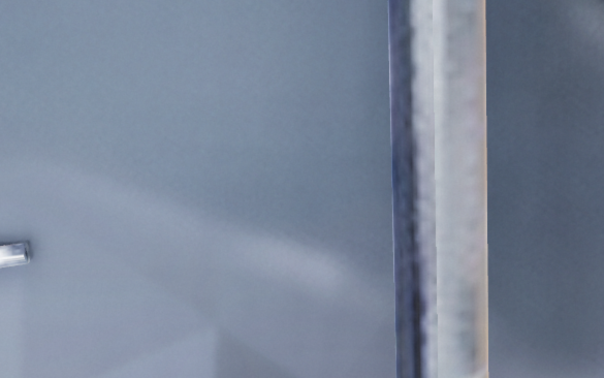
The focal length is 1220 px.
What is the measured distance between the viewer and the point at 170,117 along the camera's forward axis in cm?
17.6

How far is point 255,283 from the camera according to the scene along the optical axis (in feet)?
0.593

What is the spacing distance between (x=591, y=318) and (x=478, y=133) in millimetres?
94

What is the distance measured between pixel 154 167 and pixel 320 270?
28 millimetres

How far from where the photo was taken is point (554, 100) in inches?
6.58

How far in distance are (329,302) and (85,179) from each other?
3.9cm

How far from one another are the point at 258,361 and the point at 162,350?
0.014 m

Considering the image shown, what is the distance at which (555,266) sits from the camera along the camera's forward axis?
17.3 cm

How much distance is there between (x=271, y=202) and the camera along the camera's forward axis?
0.581 ft

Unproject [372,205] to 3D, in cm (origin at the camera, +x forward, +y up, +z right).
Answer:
(17.5, -0.2, 1.0)

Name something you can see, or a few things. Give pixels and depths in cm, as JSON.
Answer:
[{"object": "thin grey rod", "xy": [442, 119], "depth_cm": 8.6}]

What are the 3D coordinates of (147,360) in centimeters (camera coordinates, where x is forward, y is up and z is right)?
(18.6, -2.5, -2.3)

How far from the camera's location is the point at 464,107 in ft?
0.284

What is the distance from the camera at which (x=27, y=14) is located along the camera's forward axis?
0.176 m

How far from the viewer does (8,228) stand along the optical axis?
184mm
